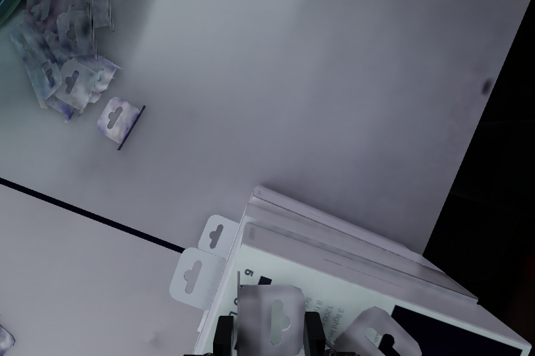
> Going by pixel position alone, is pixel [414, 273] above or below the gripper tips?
Pixel [414, 273] appears above the gripper tips in the picture.
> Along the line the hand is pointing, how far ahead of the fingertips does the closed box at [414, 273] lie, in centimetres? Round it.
It's 7 cm.
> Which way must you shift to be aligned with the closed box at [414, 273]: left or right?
For the closed box at [414, 273], it's right.
